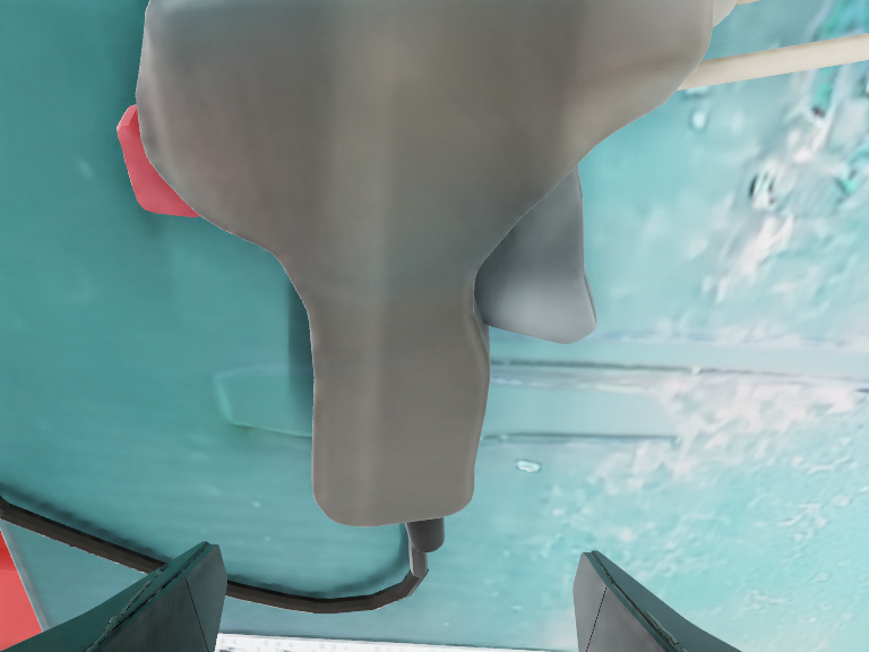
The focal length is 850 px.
[request] right shift needed to reach the black power cord @ (293, 603)? (Y/N)
[reply] N
[request] right shift needed to reach point (336, 440)? (Y/N)
[reply] N
[request] right shift needed to reach point (330, 385)? (Y/N)
[reply] N
[request] right shift needed to reach point (706, 6)? (Y/N)
[reply] Y
[request] Measured only along the gripper's pointing direction, how far away from the fingertips is the black power cord @ (293, 603)?
[reply] That'd be 2.2 in.
[request] Along the approach axis only, how far from the fingertips to point (706, 6)?
[reply] Roughly 1.2 in ahead of the tips.
